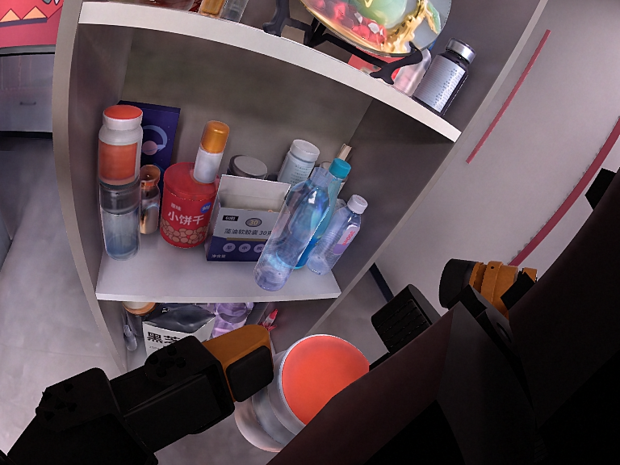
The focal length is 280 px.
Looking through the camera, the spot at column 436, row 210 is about 163.1 centimeters away.
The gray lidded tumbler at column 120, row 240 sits 34.2 centimeters from the camera.
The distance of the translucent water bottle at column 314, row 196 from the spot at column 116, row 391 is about 30.9 centimeters.
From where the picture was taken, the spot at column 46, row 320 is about 79.7 centimeters away.
